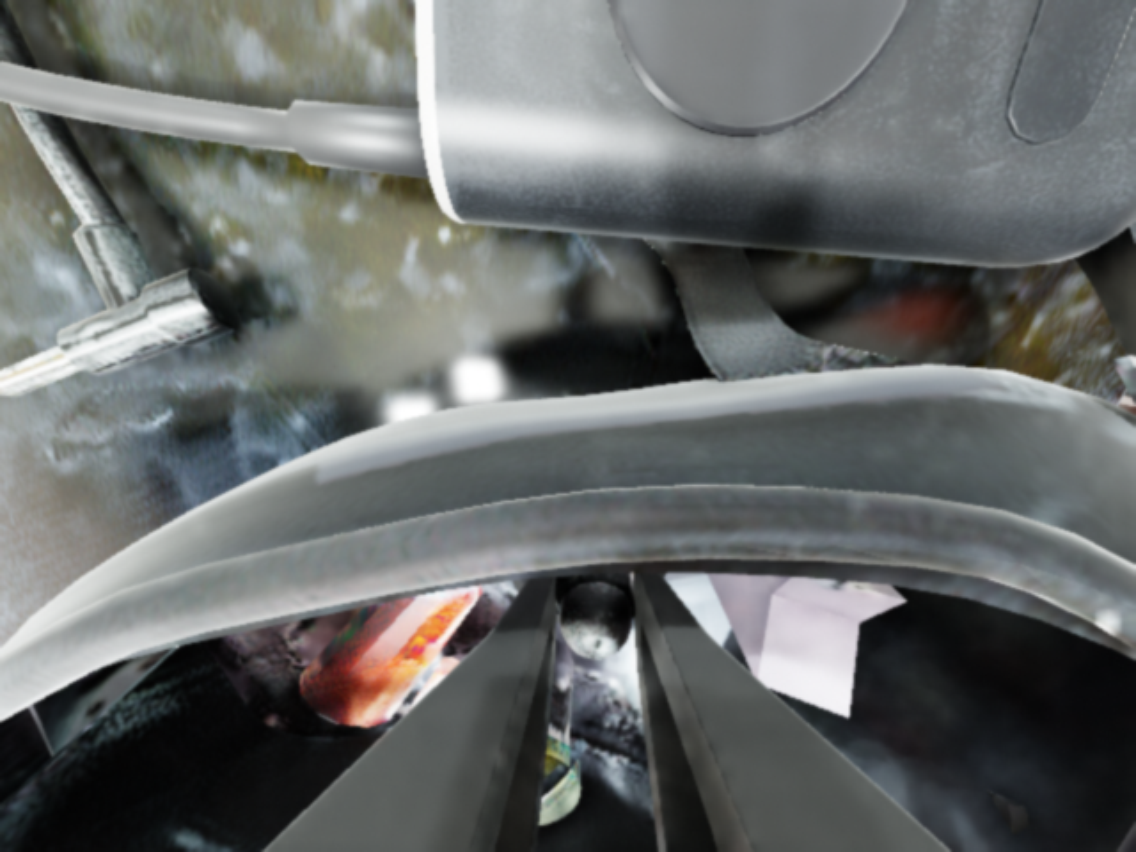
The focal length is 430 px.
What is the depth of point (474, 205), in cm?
8.6
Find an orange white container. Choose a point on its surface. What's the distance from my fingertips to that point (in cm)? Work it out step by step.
Where the fingertips would meet: pixel (595, 577), depth ≈ 10.6 cm
Orange white container: pixel (402, 655), depth ≈ 12.7 cm
Ahead = object depth - fingertip depth = 12.7 - 10.6 = 2.1 cm
Right of the fingertips ≈ -5.6 cm
Down from the fingertips ≈ 3.1 cm
Straight-line distance = √(ahead² + right² + down²) = √(2.1² + (-5.6)² + 3.1²) = 6.7 cm
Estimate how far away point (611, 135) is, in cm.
7.4
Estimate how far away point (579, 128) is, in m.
0.073
